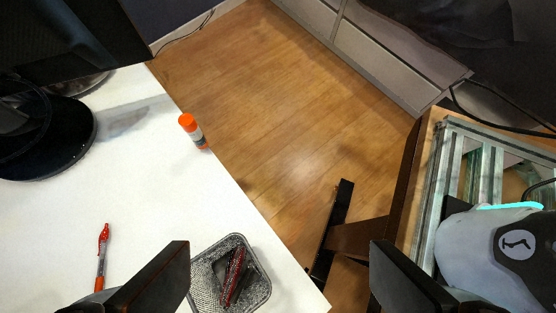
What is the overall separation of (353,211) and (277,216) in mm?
419

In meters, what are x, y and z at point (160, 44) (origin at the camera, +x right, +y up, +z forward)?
(-0.812, 0.772, 1.456)

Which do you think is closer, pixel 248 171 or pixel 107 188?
pixel 107 188

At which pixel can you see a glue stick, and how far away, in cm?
[195, 138], 41.1 cm

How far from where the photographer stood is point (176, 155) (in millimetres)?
455

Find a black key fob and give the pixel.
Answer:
(247, 274)

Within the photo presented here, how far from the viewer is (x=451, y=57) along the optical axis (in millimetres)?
1043

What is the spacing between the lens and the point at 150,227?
39.9cm

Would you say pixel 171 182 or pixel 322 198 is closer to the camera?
pixel 171 182

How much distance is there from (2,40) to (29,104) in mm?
266

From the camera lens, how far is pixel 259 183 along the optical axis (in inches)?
46.84

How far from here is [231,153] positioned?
49.10 inches

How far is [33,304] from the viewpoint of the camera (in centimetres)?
34.8

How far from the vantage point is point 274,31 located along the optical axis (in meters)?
1.638

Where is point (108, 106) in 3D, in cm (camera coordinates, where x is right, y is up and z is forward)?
(-39.5, 11.7, 49.1)

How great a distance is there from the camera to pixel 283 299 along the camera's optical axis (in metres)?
0.367

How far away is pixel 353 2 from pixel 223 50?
0.906 meters

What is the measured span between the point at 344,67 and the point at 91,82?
4.821 feet

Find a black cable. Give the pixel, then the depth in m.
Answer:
[25,147], 0.404 m

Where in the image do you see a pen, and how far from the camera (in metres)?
(100,254), 0.369 metres

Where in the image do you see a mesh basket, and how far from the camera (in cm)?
(219, 270), 37.7 cm

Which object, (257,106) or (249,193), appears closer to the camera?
(249,193)
